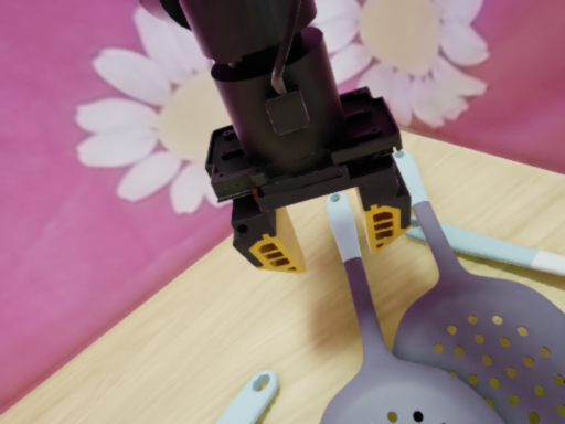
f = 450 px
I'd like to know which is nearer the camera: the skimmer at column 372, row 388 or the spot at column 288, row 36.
The spot at column 288, row 36.
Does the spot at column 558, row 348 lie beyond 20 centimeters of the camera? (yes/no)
Yes.
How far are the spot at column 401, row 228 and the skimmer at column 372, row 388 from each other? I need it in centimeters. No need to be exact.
9 centimeters.
